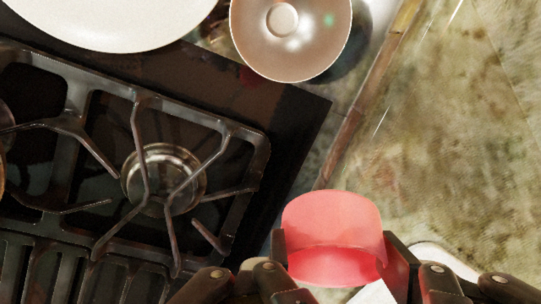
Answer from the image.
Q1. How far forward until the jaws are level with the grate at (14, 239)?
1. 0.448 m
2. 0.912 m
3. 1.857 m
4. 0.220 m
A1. 4

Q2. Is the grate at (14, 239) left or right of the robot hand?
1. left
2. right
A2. 1

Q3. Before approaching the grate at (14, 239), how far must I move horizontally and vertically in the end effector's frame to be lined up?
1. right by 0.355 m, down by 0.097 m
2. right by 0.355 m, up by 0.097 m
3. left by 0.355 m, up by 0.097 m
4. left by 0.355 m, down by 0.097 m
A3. 4

